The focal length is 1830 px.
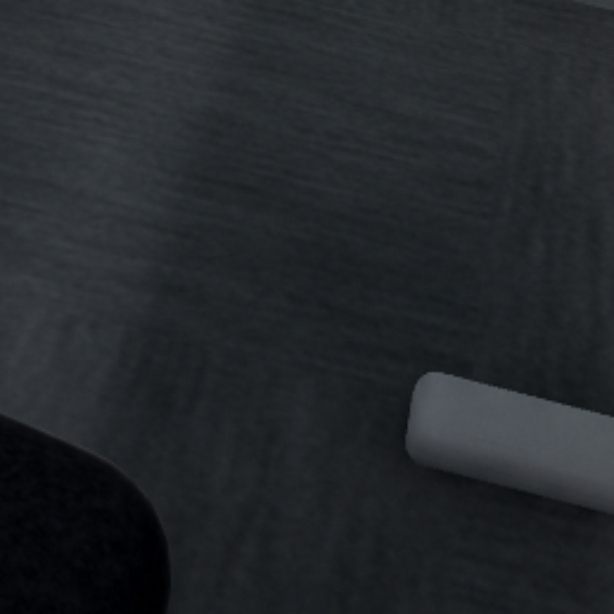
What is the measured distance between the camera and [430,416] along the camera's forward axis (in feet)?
3.904

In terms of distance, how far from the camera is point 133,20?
5.045 feet

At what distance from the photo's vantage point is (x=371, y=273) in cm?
134.3

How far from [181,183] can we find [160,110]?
0.095 m

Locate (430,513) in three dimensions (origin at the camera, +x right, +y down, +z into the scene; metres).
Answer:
(0.077, 0.130, 1.173)

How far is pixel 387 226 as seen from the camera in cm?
139.1

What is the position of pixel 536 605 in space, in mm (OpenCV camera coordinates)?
(139, 180, 1134)

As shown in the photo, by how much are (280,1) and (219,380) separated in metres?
0.501

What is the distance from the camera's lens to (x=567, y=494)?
1.190 m

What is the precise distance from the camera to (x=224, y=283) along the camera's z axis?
130.1cm

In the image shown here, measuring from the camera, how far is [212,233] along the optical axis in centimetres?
134.1

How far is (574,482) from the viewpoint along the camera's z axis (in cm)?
118.4

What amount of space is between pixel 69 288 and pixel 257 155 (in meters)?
0.231

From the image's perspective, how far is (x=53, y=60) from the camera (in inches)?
57.80

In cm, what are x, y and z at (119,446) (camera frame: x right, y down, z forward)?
(-11.8, 8.8, 116.0)
